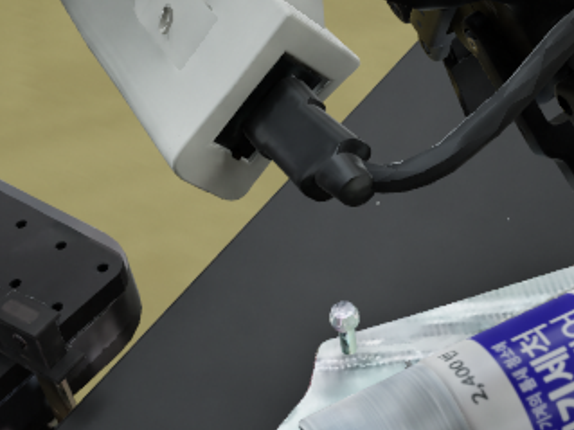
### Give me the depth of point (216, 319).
23.2 inches

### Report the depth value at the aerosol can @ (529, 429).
16.9 inches

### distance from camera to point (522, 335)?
17.5 inches

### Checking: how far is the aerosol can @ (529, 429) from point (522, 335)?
1.4 inches

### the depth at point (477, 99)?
16.4 inches

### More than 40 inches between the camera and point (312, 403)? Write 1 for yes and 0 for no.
0

